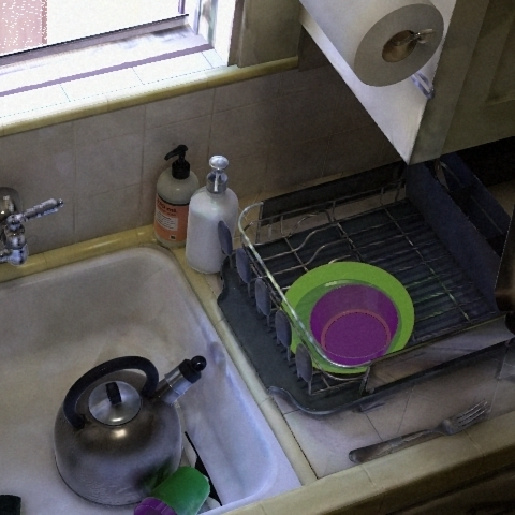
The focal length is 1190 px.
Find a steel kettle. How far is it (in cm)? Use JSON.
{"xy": [148, 451], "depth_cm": 168.1}
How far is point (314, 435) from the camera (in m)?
1.634
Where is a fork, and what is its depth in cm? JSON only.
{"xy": [455, 427], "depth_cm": 164.9}
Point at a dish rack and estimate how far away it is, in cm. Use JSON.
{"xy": [465, 332], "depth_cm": 161.2}
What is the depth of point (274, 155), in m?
1.882
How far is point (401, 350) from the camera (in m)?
1.582
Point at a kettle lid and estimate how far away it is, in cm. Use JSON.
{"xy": [114, 400], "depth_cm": 167.0}
